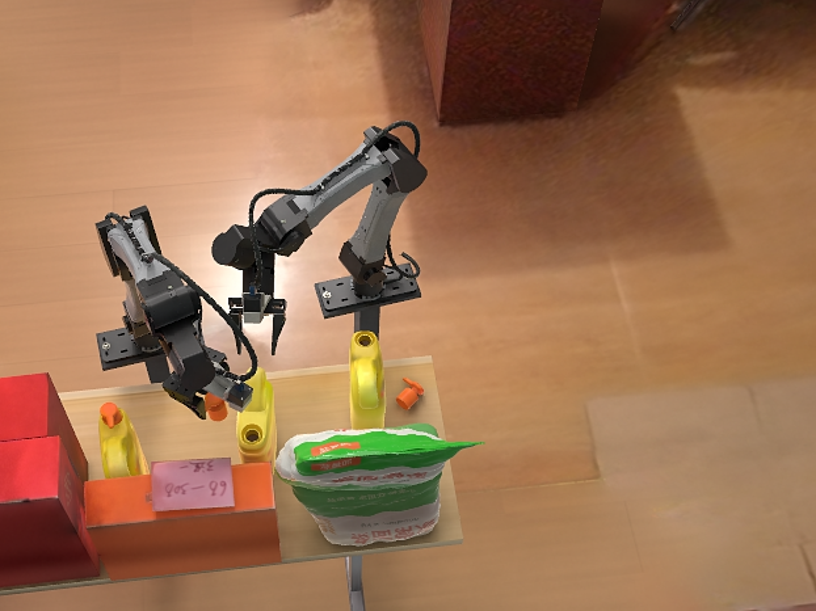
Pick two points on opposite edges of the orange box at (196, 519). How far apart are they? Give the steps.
Actual size ~ 31.0 cm
Edge pixels: (88, 532), (276, 511)
Size in the image = sqrt((276 - 88)**2 + (532 - 511)**2) = 189 px
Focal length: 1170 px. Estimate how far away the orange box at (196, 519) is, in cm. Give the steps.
Distance = focal length * actual size / size in the image = 1170 * 31.0 / 189 = 191.9 cm
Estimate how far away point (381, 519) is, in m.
2.058
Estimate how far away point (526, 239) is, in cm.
338.6
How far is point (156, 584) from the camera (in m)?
2.816
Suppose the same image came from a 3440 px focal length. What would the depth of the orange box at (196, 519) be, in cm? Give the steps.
Distance = focal length * actual size / size in the image = 3440 * 31.0 / 189 = 564.2 cm
